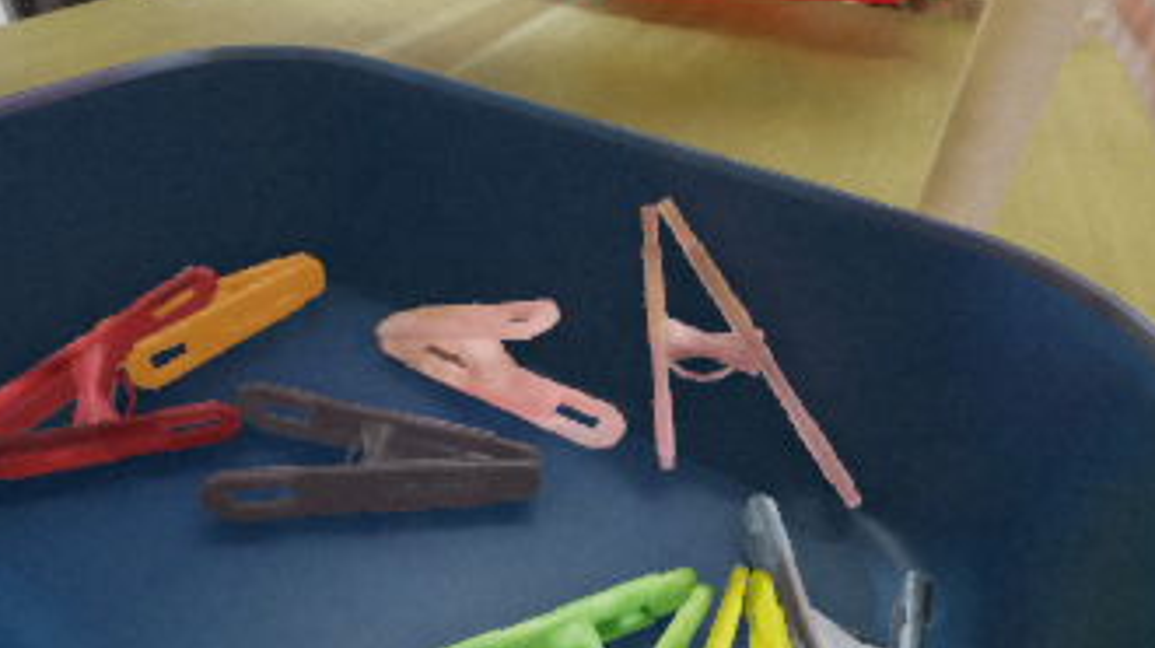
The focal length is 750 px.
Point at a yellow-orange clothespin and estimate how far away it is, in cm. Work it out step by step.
Pixel: (246, 306)
Edge pixels: (126, 369), (318, 260)
Size in pixels = sqrt((318 - 126)^2 + (369 - 260)^2) = 221 px
Real size: about 6.0 cm
Depth = focal length * real size / size in pixels = 750 * 6.0 / 221 = 20.4 cm
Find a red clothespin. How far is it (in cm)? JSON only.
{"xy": [19, 453], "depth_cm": 16.0}
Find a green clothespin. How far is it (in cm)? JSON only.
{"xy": [544, 635], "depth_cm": 13.5}
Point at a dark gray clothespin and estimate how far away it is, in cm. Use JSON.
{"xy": [502, 467], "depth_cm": 16.4}
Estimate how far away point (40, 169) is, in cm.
17.8
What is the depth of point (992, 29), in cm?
18.0
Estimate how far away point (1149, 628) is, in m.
0.101
